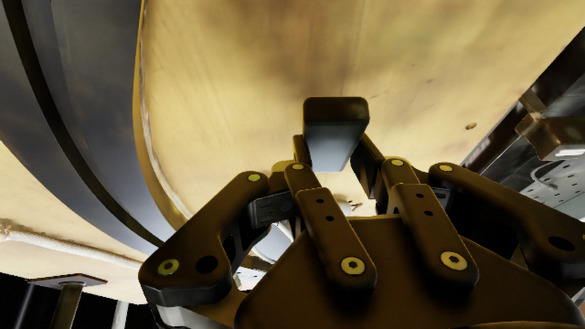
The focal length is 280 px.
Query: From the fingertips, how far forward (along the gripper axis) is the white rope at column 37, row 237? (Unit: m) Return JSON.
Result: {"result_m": 0.097}
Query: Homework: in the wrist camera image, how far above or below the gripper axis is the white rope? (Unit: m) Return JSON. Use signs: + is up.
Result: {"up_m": -0.143}
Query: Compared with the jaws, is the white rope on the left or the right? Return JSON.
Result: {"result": "left"}
